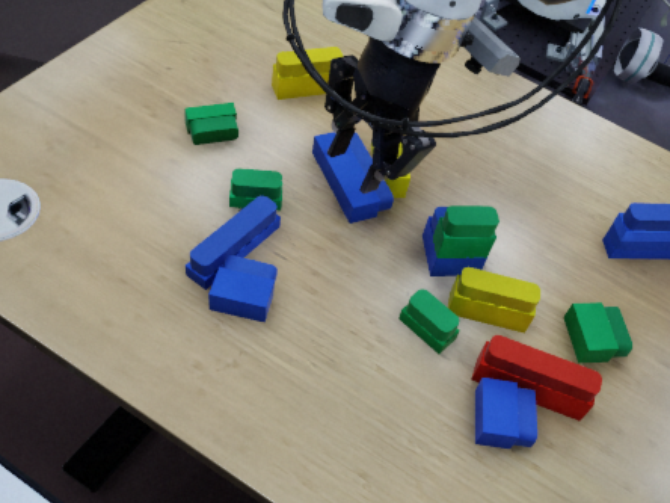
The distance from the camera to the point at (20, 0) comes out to 229.1 centimeters.
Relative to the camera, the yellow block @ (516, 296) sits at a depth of 82.8 centimeters.
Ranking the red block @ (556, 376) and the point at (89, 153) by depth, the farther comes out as the point at (89, 153).
